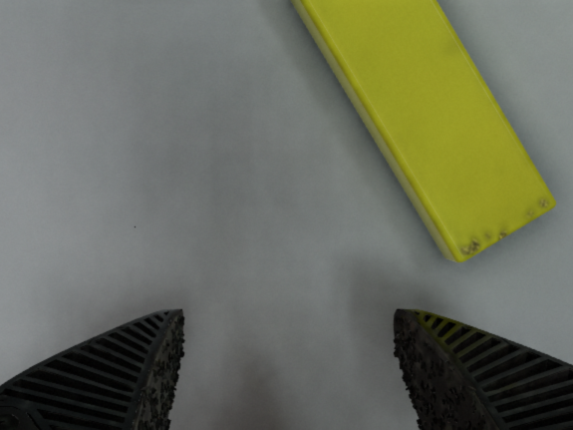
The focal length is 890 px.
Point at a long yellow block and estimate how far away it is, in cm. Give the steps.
Location: (460, 186)
Endpoints: (370, 134), (478, 70)
Apparent size = sqrt((478 - 370)**2 + (134 - 70)**2) = 126 px
Real size ~ 3.2 cm
Distance = focal length * real size / apparent size = 890 * 3.2 / 126 = 22.6 cm
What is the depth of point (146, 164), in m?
0.247
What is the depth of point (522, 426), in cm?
14.4
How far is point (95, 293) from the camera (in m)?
0.249
